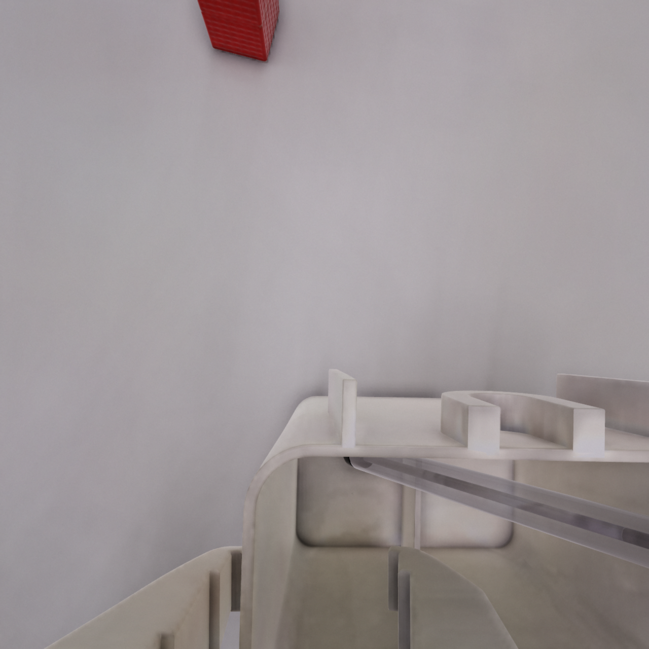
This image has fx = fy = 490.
Which one are the fingertips closer to: the spot at pixel column 369, row 378 or the spot at pixel column 8, row 5?
the spot at pixel column 369, row 378
What planar nudge makes the fingers point straight at the spot at pixel column 373, row 337? [cm]
right 2 centimetres / up 5 centimetres
If we only count the gripper's forward direction, how far is the spot at pixel column 373, row 337 from the fingertips? [cm]
about 7 centimetres
